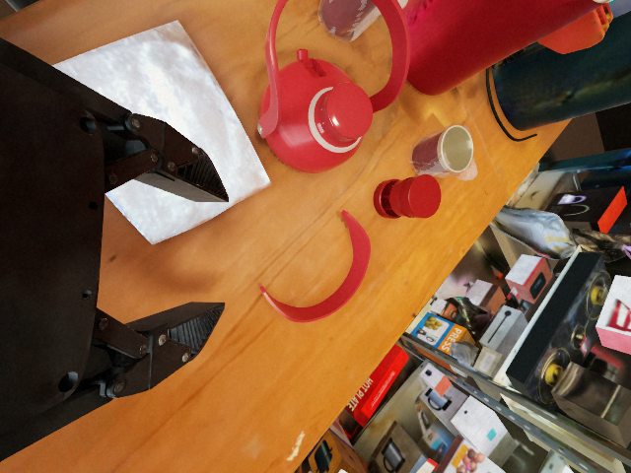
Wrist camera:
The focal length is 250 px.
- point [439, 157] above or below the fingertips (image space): Above
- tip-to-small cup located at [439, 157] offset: Right by 23.3 cm, up by 13.6 cm, forward by 15.8 cm
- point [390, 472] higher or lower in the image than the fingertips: Lower
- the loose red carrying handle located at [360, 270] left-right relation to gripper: Right
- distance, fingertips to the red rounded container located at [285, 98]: 18.1 cm
